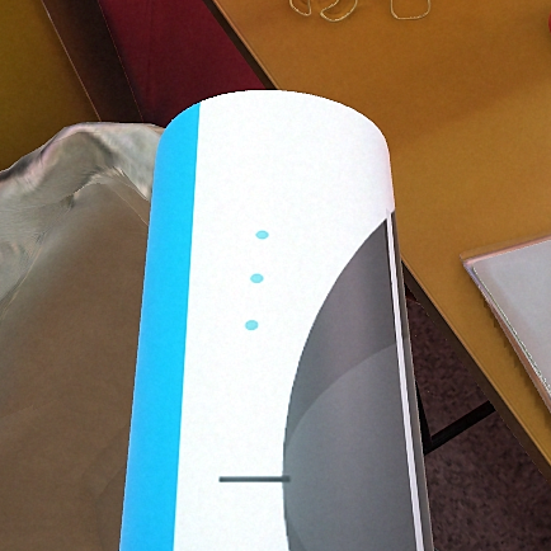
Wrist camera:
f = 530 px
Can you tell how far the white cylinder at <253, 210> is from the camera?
The camera is separated from the white cylinder at <253, 210> by 3.2 inches.
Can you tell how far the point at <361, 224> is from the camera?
The camera is separated from the point at <361, 224> by 3.4 inches.
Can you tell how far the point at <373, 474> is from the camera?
The camera is separated from the point at <373, 474> by 2.8 inches.
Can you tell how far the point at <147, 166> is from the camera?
The camera is separated from the point at <147, 166> by 7.9 inches.
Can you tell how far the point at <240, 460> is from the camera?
The camera is separated from the point at <240, 460> by 2.7 inches.
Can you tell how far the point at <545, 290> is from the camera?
The camera is separated from the point at <545, 290> by 11.7 inches.
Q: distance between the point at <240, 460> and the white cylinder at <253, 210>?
The vector from the point at <240, 460> to the white cylinder at <253, 210> has a length of 1.4 inches.
